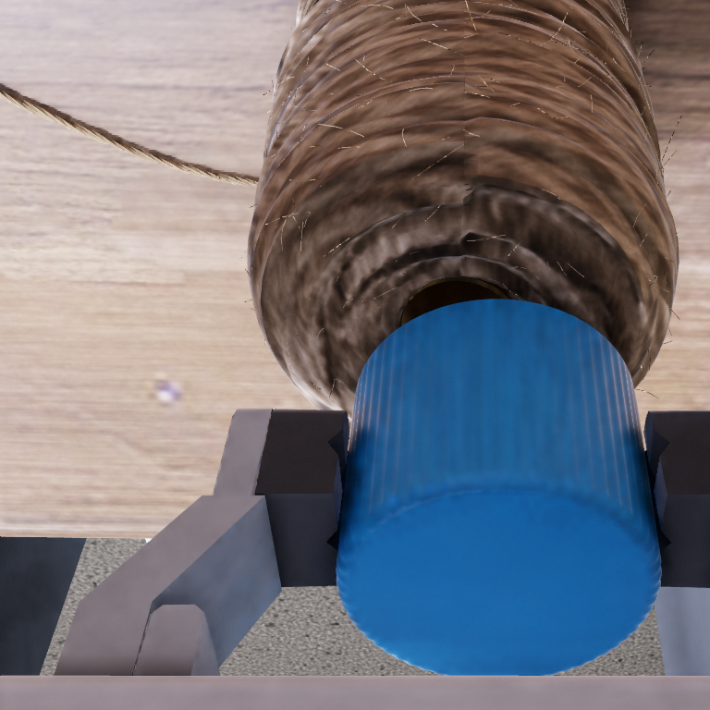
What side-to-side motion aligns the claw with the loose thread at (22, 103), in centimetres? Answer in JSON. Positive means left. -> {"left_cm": 10.7}
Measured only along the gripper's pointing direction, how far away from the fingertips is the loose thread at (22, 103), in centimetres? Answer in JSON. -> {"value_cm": 12.0}
